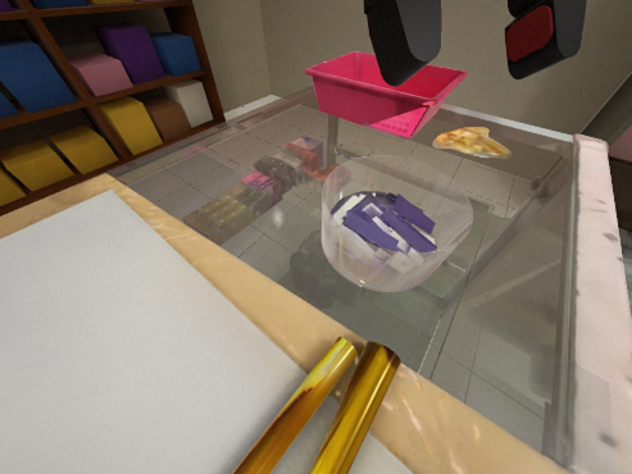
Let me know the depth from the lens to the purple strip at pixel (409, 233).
9 inches.

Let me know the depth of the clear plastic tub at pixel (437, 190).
9 inches.

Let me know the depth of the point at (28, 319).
8 inches.

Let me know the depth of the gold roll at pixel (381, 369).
7 inches.

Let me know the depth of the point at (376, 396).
6 inches.

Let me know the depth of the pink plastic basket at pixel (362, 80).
21 inches.

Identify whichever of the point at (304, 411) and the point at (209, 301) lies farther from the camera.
The point at (209, 301).

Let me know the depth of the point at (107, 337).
8 inches.

